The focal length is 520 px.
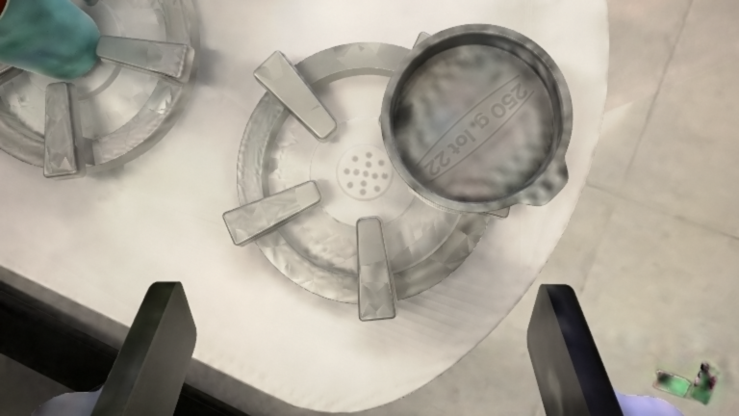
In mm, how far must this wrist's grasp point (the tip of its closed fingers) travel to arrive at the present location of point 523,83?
104

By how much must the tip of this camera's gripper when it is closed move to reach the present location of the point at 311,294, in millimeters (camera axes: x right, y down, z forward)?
(-29, 27, 137)

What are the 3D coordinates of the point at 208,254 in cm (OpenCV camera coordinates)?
(-8.5, 2.5, 27.7)

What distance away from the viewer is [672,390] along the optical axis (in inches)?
26.76

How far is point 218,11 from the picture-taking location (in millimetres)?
281

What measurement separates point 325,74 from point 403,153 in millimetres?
88

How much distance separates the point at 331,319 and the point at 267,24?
0.520 ft

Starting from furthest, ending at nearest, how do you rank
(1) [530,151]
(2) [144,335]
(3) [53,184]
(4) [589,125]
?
(3) [53,184], (4) [589,125], (1) [530,151], (2) [144,335]

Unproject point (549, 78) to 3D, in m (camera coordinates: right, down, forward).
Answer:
(0.063, -0.045, 0.184)

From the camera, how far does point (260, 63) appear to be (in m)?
0.28

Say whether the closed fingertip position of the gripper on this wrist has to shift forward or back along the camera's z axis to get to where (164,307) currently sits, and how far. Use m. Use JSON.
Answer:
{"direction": "back", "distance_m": 0.024}

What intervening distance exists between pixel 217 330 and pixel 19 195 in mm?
133

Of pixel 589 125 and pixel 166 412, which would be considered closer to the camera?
pixel 166 412

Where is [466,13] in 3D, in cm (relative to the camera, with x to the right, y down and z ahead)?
(5.0, -10.0, 27.0)

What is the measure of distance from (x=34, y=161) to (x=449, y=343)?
0.23 metres

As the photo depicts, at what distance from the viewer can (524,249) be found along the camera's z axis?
0.865 ft

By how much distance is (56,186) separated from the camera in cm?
28.5

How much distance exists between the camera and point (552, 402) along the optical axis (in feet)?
0.37

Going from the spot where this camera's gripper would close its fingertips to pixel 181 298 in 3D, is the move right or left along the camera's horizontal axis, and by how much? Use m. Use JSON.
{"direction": "left", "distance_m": 0.042}

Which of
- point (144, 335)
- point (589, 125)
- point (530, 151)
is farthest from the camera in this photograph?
point (589, 125)

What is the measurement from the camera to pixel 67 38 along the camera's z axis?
0.799 ft

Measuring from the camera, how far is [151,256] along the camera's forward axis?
0.28m

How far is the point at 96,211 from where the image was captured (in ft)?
0.93

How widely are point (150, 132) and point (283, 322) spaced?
11.9cm

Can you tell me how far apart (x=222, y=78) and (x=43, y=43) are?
81mm

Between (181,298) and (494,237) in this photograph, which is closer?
(181,298)

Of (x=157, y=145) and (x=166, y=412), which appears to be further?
(x=157, y=145)
